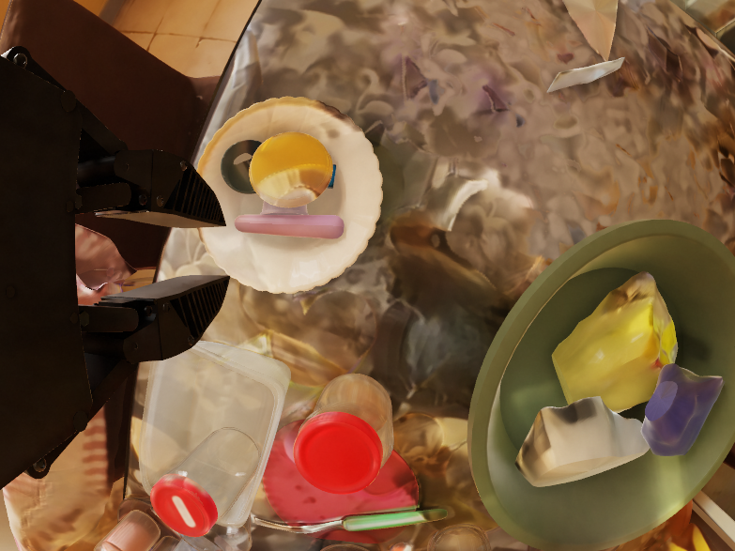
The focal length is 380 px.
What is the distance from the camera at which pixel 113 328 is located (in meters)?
0.093

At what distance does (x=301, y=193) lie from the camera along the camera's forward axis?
0.276 metres

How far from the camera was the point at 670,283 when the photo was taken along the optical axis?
0.906ft

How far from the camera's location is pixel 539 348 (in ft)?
1.009

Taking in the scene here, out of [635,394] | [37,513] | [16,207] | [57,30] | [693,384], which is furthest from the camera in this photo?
[37,513]

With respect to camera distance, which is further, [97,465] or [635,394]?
[97,465]

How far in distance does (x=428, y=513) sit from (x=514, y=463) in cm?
10.7

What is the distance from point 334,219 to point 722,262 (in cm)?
31.8

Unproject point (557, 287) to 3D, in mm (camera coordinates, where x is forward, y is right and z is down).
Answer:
(223, 122, 8)

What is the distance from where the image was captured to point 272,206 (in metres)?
0.287

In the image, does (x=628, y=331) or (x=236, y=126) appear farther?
(x=236, y=126)

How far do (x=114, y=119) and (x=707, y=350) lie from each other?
2.605 feet

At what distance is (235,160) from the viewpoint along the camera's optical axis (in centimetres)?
29.2

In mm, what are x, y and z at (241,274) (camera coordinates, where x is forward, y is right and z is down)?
(290, -100, 0)

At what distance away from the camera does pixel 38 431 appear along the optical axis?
51mm

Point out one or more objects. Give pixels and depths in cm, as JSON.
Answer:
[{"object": "green handled utensil", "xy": [395, 519], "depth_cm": 33.0}, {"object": "cream flat scrap", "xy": [599, 22], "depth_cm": 27.5}, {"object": "yellow round cap", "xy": [297, 165], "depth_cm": 27.7}, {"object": "purple stick", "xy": [298, 225], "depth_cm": 28.5}]

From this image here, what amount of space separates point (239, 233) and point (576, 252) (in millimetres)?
255

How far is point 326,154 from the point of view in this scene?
0.282m
